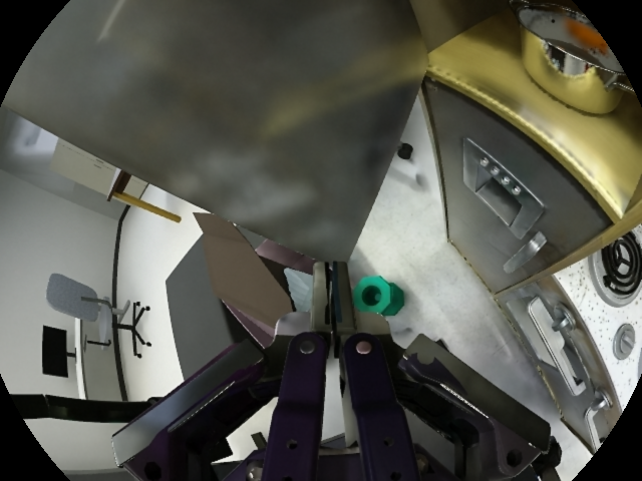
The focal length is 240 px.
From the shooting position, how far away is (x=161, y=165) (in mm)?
62

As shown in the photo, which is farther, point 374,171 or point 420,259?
point 420,259

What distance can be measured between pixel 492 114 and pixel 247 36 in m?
0.227

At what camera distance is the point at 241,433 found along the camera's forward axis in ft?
3.312

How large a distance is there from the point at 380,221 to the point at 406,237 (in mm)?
137

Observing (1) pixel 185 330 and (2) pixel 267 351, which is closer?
(2) pixel 267 351

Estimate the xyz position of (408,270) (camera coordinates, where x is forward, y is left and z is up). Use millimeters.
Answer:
(872, -337, -113)

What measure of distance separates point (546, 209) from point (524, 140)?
3.45 inches

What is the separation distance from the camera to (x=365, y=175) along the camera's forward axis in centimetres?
15.9

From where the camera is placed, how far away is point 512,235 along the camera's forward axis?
300mm

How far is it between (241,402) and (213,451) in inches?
14.98

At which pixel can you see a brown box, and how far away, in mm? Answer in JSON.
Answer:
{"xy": [243, 284], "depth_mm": 529}

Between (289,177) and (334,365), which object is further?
(334,365)

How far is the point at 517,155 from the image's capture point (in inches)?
6.95

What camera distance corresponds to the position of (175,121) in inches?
2.37

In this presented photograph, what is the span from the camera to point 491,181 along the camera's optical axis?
0.316 meters

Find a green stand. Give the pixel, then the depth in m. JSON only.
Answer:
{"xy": [379, 294], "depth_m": 0.770}

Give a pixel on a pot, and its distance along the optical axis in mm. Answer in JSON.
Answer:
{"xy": [527, 64], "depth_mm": 121}

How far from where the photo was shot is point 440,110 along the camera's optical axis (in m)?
0.252

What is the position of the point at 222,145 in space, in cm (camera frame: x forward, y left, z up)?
(7.7, 3.6, 3.4)
